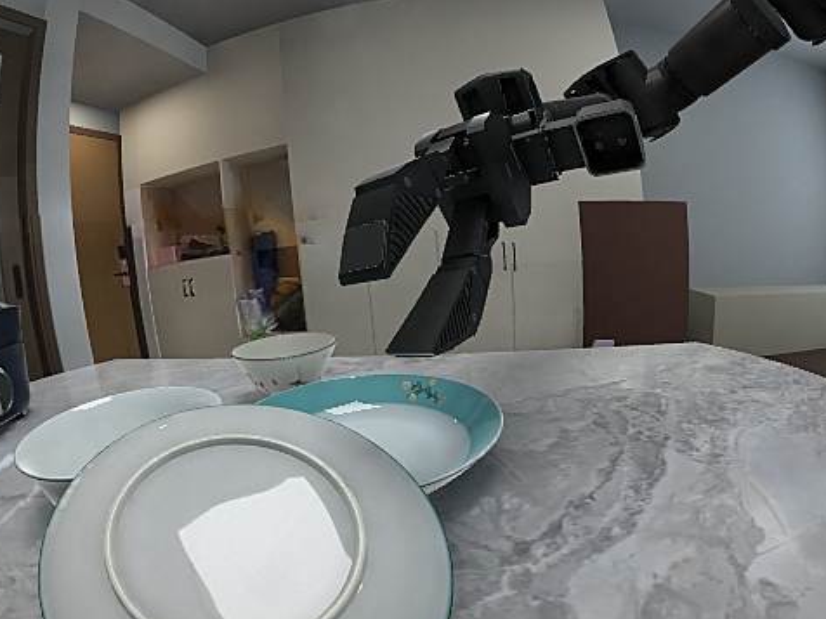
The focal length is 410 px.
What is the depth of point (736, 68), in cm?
28.1
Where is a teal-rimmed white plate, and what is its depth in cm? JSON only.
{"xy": [153, 583], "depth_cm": 12.1}
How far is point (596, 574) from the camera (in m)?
0.150
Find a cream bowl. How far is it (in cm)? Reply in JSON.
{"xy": [301, 356], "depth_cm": 38.0}
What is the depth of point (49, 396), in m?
0.518
